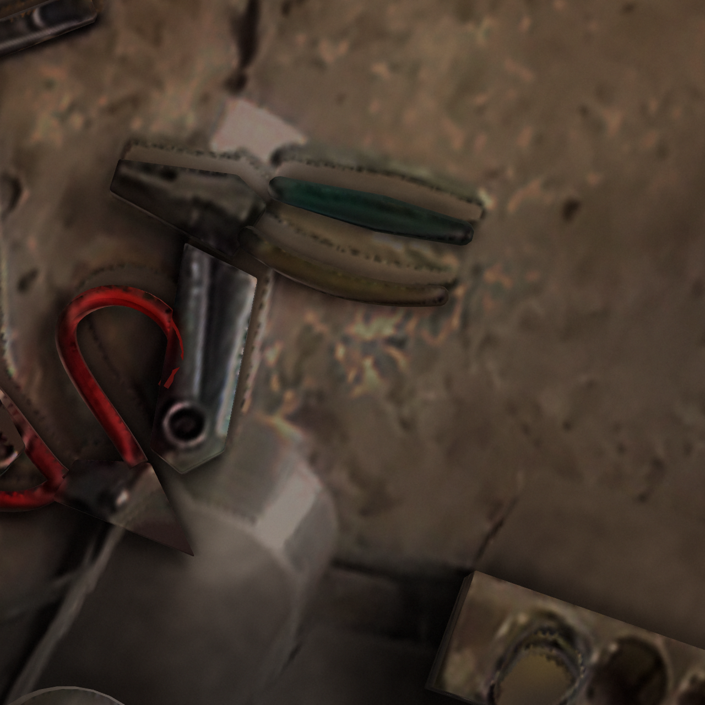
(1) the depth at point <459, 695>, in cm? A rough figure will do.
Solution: 96 cm
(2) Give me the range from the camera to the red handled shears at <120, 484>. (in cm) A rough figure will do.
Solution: 102 cm
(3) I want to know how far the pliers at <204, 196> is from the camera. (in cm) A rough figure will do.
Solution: 104 cm
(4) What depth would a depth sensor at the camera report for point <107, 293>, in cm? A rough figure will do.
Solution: 103 cm
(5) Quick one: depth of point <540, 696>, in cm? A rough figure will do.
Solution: 97 cm
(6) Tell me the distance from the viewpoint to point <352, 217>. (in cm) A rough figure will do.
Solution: 104 cm
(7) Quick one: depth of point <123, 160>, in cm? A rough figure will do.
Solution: 104 cm
